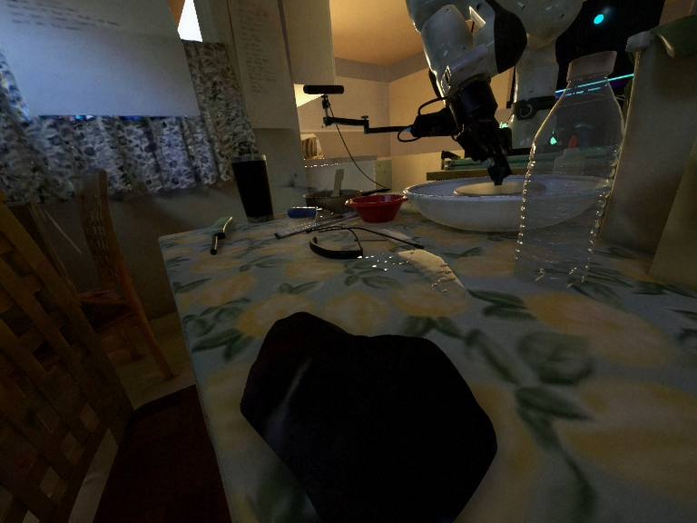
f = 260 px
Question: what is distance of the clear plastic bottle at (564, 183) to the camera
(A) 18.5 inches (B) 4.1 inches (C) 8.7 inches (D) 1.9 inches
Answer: (C) 8.7 inches

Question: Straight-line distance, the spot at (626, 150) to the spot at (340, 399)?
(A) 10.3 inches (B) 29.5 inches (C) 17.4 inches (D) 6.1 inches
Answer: (C) 17.4 inches

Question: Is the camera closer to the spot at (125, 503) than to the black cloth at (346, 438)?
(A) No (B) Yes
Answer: (A) No

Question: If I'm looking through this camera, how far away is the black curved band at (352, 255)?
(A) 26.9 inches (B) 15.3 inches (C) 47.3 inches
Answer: (B) 15.3 inches

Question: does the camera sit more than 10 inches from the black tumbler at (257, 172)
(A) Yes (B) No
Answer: (A) Yes

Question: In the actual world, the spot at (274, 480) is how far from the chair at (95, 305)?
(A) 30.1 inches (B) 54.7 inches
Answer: (B) 54.7 inches

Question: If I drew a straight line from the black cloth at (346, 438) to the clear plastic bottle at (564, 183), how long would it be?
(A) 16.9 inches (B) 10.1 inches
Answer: (B) 10.1 inches

